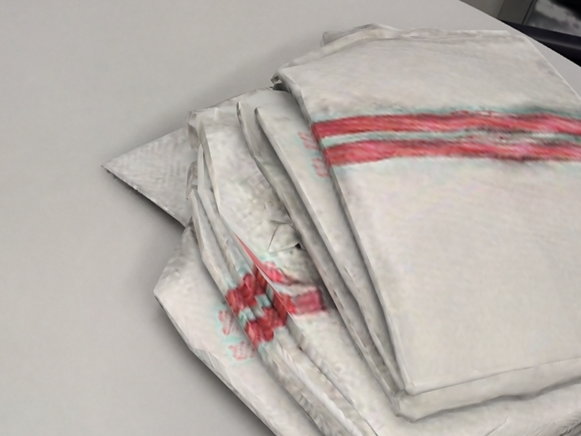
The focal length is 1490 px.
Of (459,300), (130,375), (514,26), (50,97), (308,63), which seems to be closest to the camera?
(459,300)

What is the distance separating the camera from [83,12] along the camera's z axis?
0.716 meters

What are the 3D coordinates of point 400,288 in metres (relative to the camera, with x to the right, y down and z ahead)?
(0.040, 0.025, 0.537)

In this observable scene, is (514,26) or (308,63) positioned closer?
(308,63)

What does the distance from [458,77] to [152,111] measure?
143mm

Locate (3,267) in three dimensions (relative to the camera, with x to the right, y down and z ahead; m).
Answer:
(-0.117, 0.020, 0.607)

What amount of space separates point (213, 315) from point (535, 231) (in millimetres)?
129

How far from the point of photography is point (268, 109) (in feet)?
1.927

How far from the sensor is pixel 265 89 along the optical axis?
0.648 meters

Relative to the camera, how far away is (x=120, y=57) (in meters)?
0.701

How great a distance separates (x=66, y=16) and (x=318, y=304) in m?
0.229

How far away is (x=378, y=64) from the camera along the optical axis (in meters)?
0.625

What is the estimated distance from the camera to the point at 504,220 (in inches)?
22.48

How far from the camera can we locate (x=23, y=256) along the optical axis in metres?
0.613

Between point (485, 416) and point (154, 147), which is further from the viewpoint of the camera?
point (154, 147)

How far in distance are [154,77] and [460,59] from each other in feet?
0.474

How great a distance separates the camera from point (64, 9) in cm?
71.4
